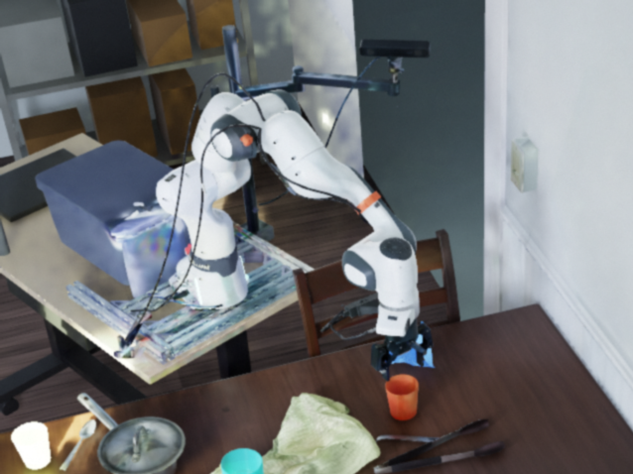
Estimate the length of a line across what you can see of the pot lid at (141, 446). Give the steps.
True size ≈ 19.3 cm
Edges: (98, 457), (184, 436)
Size in the image = √((184 - 98)² + (457 - 436)²) = 89 px
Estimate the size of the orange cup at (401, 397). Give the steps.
True size ≈ 10.6 cm
Edges: (401, 374), (401, 420)
Size in the image = 420 - 374 = 46 px
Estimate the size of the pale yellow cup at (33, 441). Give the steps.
True size ≈ 10.9 cm
Edges: (24, 423), (45, 466)
Size in the image = √((45 - 24)² + (466 - 423)²) = 48 px
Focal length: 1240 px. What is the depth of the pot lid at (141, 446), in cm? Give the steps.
Depth = focal length · true size / size in the image = 1240 · 19.3 / 89 = 268.9 cm
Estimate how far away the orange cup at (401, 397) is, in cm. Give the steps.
Depth = focal length · true size / size in the image = 1240 · 10.6 / 46 = 285.7 cm
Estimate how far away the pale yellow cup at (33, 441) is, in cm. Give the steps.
Depth = focal length · true size / size in the image = 1240 · 10.9 / 48 = 281.6 cm
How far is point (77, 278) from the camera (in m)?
3.386
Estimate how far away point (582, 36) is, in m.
2.626
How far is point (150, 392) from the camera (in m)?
4.214
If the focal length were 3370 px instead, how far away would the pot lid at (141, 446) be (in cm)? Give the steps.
Depth = focal length · true size / size in the image = 3370 · 19.3 / 89 = 730.8 cm
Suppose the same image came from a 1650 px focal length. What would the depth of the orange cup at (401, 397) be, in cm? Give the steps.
Depth = focal length · true size / size in the image = 1650 · 10.6 / 46 = 380.2 cm
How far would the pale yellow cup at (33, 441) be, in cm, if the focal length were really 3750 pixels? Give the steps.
Depth = focal length · true size / size in the image = 3750 · 10.9 / 48 = 851.6 cm
